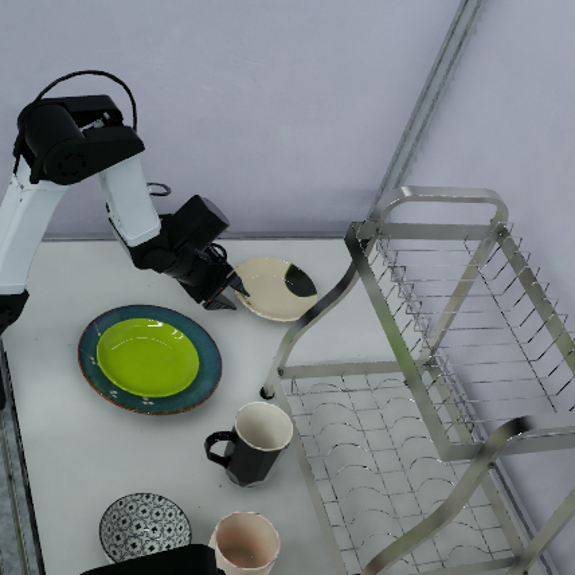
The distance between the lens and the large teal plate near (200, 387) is 1.5 m.
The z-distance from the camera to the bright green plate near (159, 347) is 1.6 m.
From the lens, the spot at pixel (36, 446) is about 1.4 m away.
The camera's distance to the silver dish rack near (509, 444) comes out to 1.1 m.
